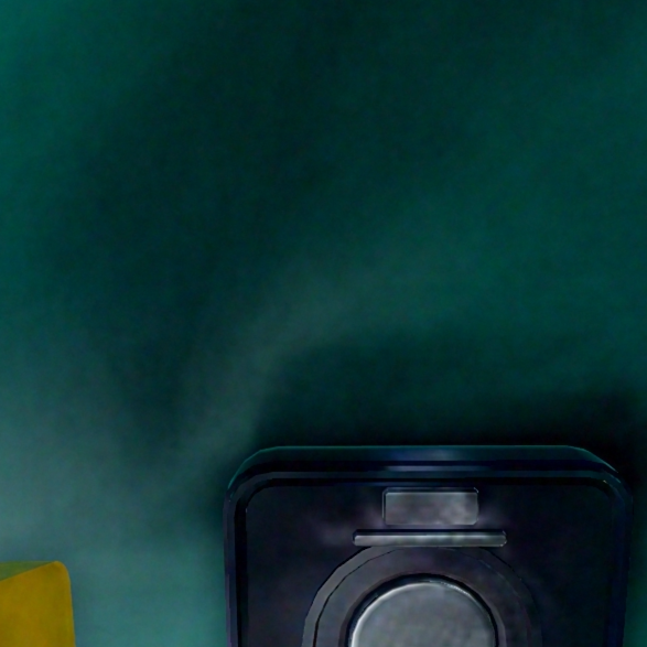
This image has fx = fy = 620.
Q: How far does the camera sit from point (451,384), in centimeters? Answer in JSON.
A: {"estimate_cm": 7.7}
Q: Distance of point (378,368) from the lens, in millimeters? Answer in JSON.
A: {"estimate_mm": 76}
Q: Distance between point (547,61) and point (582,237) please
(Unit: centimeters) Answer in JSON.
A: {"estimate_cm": 2.1}
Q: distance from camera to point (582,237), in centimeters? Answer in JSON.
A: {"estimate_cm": 7.4}
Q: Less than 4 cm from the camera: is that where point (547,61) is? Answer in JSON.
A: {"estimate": false}
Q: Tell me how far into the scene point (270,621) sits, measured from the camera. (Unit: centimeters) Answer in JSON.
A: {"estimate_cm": 7.1}
